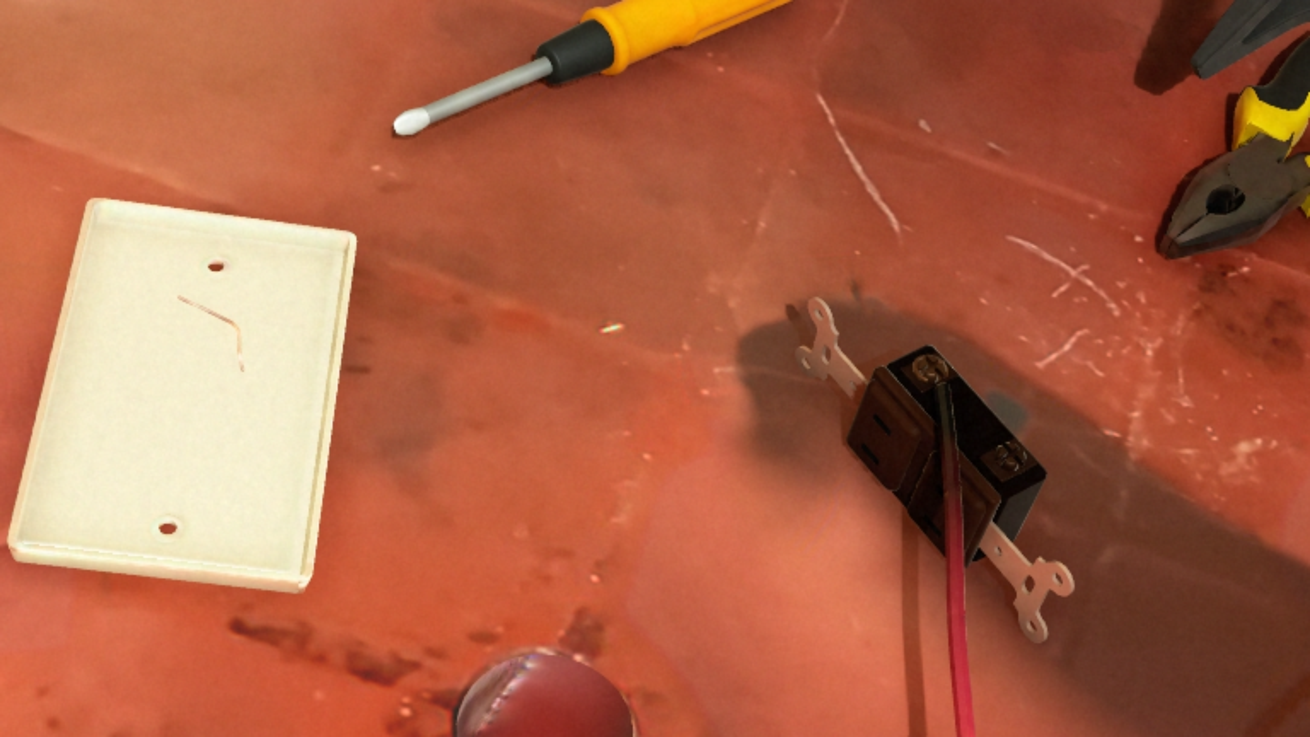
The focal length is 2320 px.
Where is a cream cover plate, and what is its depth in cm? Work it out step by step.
Position in the image: (144, 408)
Edge pixels: (44, 377), (332, 416)
Size in the image = √((332 - 44)² + (416 - 377)²) = 291 px
True size ≈ 7.2 cm
Distance from the camera = focal length · true size / size in the image = 2320 · 7.2 / 291 = 57.4 cm
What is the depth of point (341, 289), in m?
0.613
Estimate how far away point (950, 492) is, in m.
0.567
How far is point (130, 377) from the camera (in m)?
0.587
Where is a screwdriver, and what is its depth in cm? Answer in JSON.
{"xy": [643, 24], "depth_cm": 68.3}
